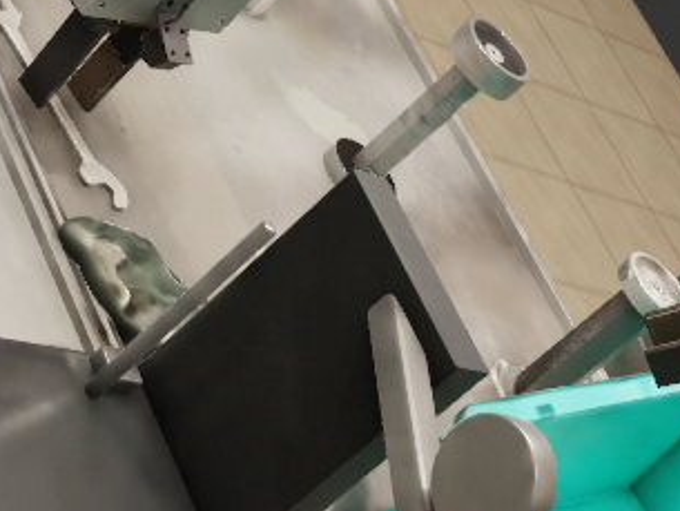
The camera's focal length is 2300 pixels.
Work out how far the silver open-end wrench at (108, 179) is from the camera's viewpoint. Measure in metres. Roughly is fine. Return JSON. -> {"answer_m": 1.51}
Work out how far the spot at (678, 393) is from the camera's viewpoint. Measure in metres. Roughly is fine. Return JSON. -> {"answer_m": 1.61}
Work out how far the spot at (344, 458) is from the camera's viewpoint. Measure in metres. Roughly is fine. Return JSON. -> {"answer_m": 1.13}
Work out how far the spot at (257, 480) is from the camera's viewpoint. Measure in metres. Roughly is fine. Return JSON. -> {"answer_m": 1.17}
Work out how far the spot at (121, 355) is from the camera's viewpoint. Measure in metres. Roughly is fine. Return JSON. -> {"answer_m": 1.17}
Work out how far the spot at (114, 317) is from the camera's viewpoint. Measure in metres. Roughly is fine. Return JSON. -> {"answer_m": 1.40}
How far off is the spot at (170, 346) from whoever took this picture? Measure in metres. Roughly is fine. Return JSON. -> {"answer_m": 1.22}
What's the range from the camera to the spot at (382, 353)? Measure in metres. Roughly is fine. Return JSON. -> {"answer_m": 1.11}
